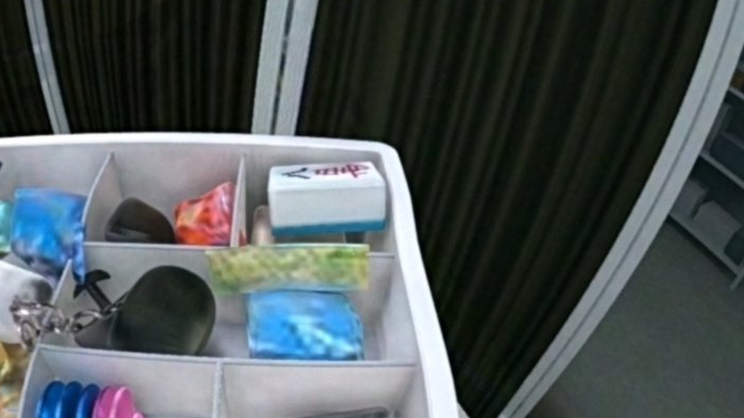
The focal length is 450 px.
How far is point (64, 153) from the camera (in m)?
0.170
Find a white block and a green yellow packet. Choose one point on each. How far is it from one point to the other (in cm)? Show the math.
White block: at (297, 192), depth ≈ 15.6 cm
Green yellow packet: at (256, 264), depth ≈ 15.0 cm
Difference across the image ≈ 2.9 cm
Depth difference = 15.6 − 15.0 = 0.6 cm
Straight-line distance = √(difference across the image² + depth difference²) = √(2.9² + 0.6²) = 3.0 cm
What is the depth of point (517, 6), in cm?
48.2
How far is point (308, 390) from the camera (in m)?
0.131
